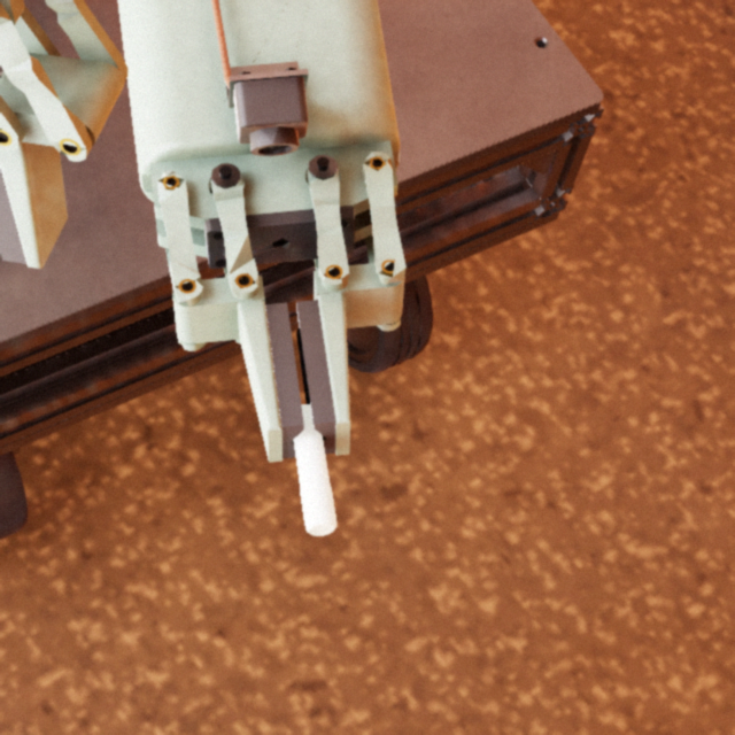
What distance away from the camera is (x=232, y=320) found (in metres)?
0.686

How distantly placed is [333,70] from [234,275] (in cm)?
9.5

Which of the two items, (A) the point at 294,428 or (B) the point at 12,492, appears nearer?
(A) the point at 294,428

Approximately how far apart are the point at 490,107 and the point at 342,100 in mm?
598

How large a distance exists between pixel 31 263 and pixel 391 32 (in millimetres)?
788

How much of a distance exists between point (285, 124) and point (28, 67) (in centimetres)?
18.5

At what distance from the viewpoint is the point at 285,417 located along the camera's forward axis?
654mm

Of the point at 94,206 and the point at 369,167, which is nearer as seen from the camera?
the point at 369,167

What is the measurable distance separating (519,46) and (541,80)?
1.24 inches

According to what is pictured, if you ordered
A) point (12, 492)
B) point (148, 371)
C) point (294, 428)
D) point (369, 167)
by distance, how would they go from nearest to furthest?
point (294, 428) < point (369, 167) < point (148, 371) < point (12, 492)

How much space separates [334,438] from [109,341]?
634 mm

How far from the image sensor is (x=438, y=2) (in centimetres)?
134.2

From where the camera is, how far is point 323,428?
2.154ft

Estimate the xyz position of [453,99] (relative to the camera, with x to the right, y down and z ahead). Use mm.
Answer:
(56, -177, 1299)

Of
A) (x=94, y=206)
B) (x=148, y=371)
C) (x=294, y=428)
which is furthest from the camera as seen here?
(x=148, y=371)

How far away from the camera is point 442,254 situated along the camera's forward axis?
1.377 m

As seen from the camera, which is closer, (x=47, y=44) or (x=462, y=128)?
(x=47, y=44)

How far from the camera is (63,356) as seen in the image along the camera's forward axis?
1265mm

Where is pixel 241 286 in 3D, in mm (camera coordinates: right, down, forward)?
(-43, -28, 674)

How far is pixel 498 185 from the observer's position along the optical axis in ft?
4.561

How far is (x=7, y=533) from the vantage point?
55.68 inches

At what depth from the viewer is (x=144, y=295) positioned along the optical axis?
3.931 feet

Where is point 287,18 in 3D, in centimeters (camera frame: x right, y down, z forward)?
(-3.0, -13.0, 73.3)
